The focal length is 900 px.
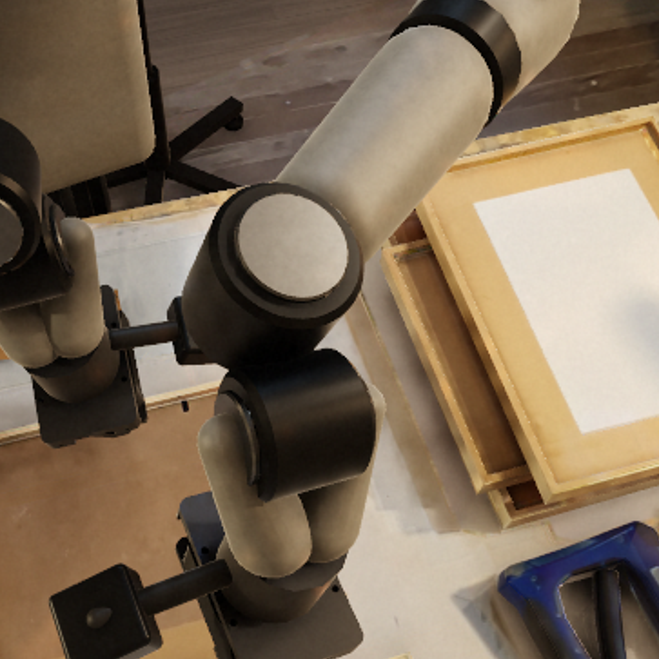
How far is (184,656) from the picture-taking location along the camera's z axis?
603mm

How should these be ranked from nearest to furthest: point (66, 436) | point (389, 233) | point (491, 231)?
1. point (389, 233)
2. point (66, 436)
3. point (491, 231)

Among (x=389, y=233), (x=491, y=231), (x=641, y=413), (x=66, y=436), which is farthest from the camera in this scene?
(x=491, y=231)

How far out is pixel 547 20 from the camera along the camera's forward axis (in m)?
0.46

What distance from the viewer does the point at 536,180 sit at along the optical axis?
0.81 metres

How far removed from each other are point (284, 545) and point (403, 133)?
183 mm

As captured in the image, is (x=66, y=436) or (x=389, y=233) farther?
(x=66, y=436)

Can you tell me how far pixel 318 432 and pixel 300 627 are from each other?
0.13 metres

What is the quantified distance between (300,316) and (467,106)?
0.14 m

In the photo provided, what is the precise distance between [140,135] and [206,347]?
514mm

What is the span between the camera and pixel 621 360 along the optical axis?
71.6 cm

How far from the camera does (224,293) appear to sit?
1.120 feet

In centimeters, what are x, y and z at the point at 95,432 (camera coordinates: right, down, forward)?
(-15.2, 6.7, 56.6)

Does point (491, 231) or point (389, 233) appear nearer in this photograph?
point (389, 233)

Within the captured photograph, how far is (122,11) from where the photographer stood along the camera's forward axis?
732 mm

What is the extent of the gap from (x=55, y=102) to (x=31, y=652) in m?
0.45

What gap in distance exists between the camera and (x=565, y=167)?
81.7cm

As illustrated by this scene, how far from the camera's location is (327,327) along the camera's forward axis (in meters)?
0.36

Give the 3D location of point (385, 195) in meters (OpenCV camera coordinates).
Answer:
(0.022, -0.054, 0.389)

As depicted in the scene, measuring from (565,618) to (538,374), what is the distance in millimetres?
184

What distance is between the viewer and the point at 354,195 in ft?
1.24

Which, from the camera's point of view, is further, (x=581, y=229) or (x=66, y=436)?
(x=581, y=229)

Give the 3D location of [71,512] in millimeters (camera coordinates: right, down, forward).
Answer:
(-196, 139, 654)
